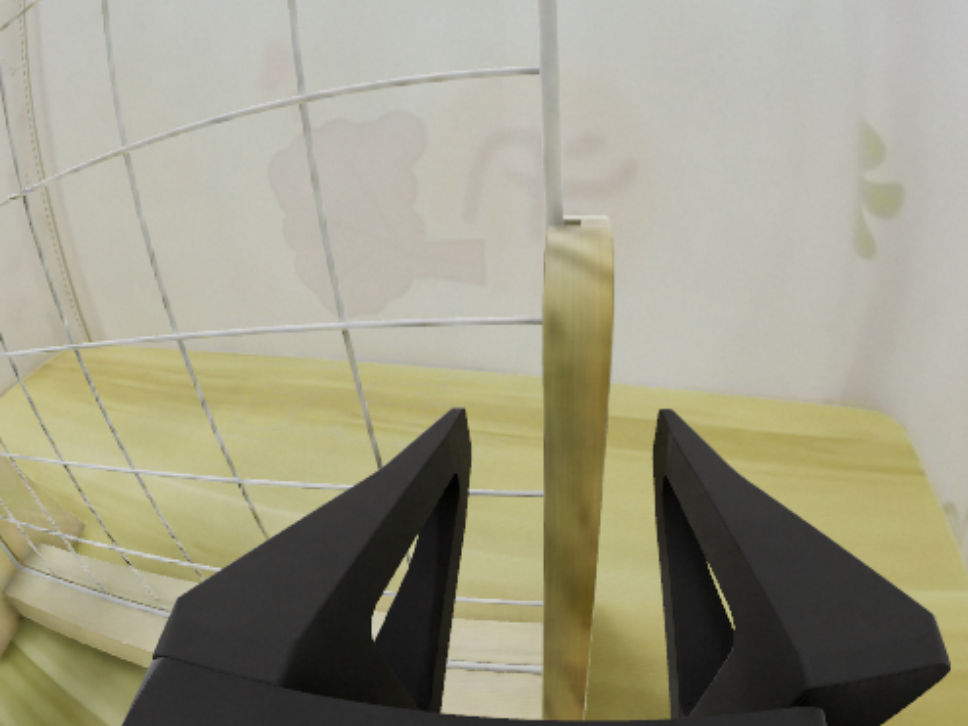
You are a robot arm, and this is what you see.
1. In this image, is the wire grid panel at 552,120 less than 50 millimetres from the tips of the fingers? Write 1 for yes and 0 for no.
0
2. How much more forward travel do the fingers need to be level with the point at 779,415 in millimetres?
211 millimetres
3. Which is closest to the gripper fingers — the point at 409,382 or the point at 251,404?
The point at 409,382
